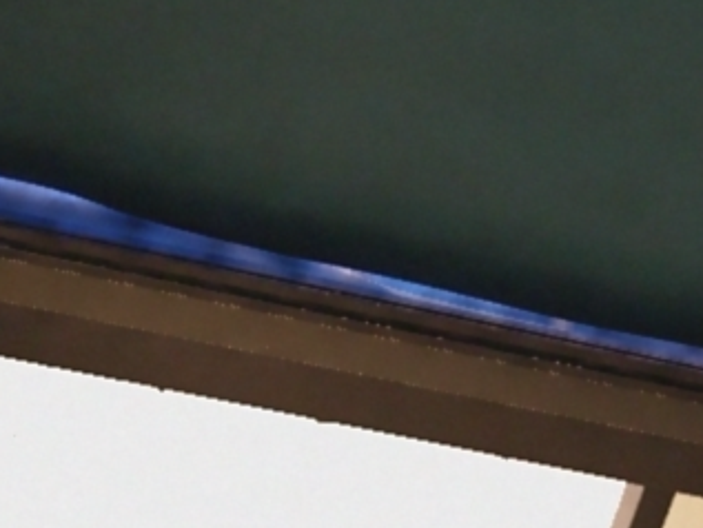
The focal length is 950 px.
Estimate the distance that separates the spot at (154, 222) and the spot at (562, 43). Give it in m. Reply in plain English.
My estimate is 0.283 meters.
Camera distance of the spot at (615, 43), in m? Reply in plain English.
The spot at (615, 43) sits about 0.572 meters away.
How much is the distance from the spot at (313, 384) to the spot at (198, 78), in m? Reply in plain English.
It's about 0.222 meters.
